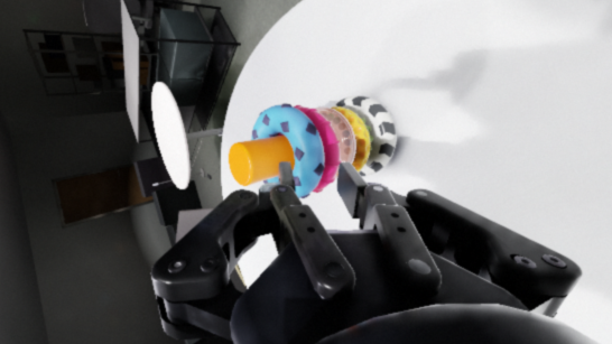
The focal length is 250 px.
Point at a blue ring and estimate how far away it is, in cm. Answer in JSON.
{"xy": [297, 122], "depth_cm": 21.7}
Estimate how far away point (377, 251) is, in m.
0.088
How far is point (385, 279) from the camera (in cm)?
7.7
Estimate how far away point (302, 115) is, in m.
0.221
